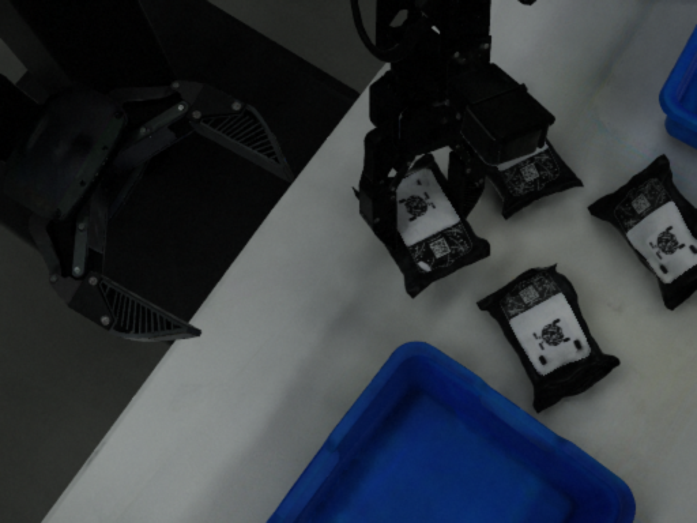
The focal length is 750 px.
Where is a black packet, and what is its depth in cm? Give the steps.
Location: (528, 309)
Opposite edges: (512, 280), (582, 393)
Size in pixels = sqrt((582 - 512)**2 + (393 - 280)**2) = 133 px
Actual size ~ 12.1 cm
Distance = focal length * actual size / size in pixels = 750 * 12.1 / 133 = 68.2 cm
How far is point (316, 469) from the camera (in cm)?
63.2
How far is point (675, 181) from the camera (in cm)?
76.7
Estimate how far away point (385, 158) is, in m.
0.626
